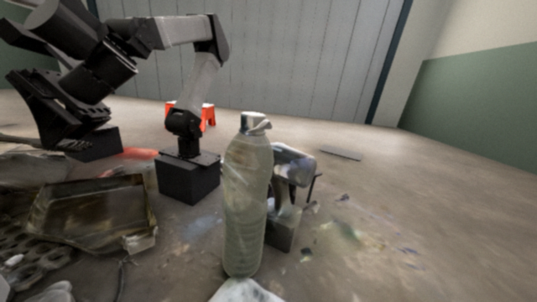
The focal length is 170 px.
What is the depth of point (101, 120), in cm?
34.5
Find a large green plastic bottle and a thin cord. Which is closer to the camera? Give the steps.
Large green plastic bottle: at (256, 153), depth ≈ 25.0 cm
Thin cord: at (119, 285), depth ≈ 30.5 cm
Depths: 25.0 < 30.5
Answer: large green plastic bottle
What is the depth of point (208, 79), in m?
0.525
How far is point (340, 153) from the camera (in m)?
1.110
